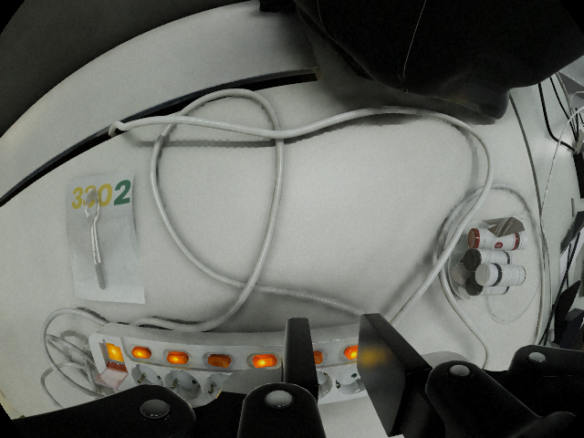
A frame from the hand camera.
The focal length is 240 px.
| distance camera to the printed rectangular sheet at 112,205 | 21 cm. |
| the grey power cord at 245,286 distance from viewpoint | 21 cm. |
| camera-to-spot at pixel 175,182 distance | 23 cm. |
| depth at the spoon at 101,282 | 21 cm. |
